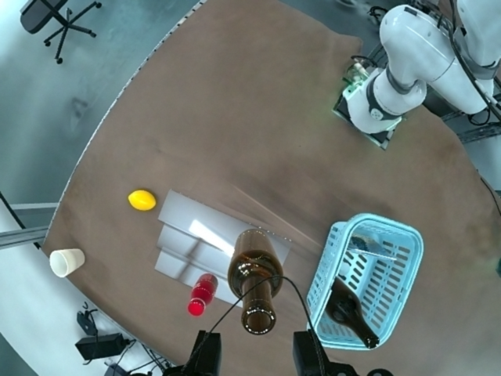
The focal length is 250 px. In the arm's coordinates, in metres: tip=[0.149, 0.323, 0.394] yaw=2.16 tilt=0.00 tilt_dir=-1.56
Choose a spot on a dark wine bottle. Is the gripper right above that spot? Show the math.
Dark wine bottle: pixel (342, 315)
Going straight down, the gripper lands at: (253, 248)
Gap right in the image ≈ 0.196 m
Gap up in the image ≈ -0.160 m
Image right, in the arm's axes = (cos(yaw), sin(yaw)) = (cos(2.16), sin(2.16)) = (-0.556, 0.831)
Image up, in the arm's axes = (-sin(yaw), cos(yaw)) = (-0.831, -0.556)
Move = gap right * image right + gap up * image up = 0.196 * (-0.556, 0.831) + (-0.160) * (-0.831, -0.556) = (0.024, 0.252) m
New position = tip + move = (0.149, 0.323) + (0.024, 0.252) = (0.173, 0.575) m
Length of the move = sqrt(0.024^2 + 0.252^2) = 0.253 m
Lined up (within 0.02 m)? 0.253 >= 0.02, so no
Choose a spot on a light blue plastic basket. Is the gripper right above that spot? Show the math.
Light blue plastic basket: pixel (315, 308)
Going straight down, the gripper lands at: (253, 248)
Gap right in the image ≈ 0.137 m
Gap up in the image ≈ -0.142 m
Image right, in the arm's axes = (cos(yaw), sin(yaw)) = (cos(2.16), sin(2.16)) = (-0.556, 0.831)
Image up, in the arm's axes = (-sin(yaw), cos(yaw)) = (-0.831, -0.556)
Move = gap right * image right + gap up * image up = 0.137 * (-0.556, 0.831) + (-0.142) * (-0.831, -0.556) = (0.042, 0.193) m
New position = tip + move = (0.149, 0.323) + (0.042, 0.193) = (0.191, 0.516) m
Length of the move = sqrt(0.042^2 + 0.193^2) = 0.198 m
Lined up (within 0.02 m)? 0.198 >= 0.02, so no
